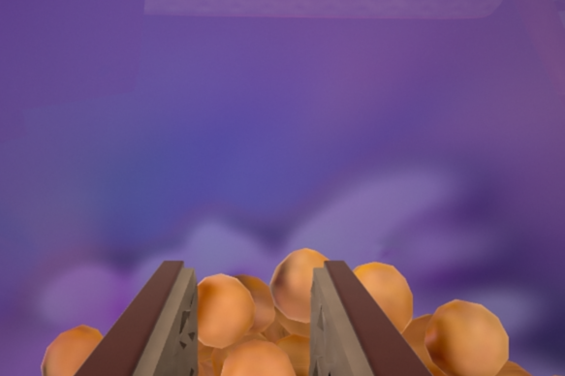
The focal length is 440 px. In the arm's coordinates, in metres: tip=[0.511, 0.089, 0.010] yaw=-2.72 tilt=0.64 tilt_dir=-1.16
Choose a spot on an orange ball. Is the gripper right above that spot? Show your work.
Orange ball: pixel (265, 370)
Going straight down, the gripper lands at: (253, 352)
Error right in the image: about 0.002 m
Error up in the image: about -0.004 m
Image right, in the arm's axes = (cos(yaw), sin(yaw)) = (cos(-2.72), sin(-2.72)) = (-0.912, -0.409)
Image up, in the arm's axes = (-sin(yaw), cos(yaw)) = (0.409, -0.912)
Move = error right * image right + error up * image up = 0.002 * (-0.912, -0.409) + (-0.004) * (0.409, -0.912) = (-0.003, 0.003) m
New position = tip + move = (0.511, 0.089) + (-0.003, 0.003) = (0.508, 0.092) m
Length of the move = sqrt((-0.003)^2 + 0.003^2) = 0.004 m
Lined up (within 0.02 m)? 0.004 < 0.02, so yes
